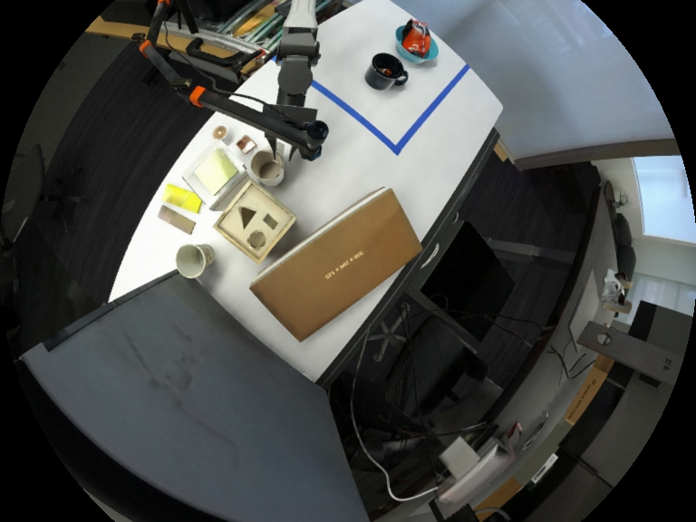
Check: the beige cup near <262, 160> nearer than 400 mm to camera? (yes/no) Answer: no
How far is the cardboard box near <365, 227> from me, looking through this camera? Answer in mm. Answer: 550
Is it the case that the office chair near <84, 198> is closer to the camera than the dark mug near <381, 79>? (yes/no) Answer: no
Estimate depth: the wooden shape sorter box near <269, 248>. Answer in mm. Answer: 512
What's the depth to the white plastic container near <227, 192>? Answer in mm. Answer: 488
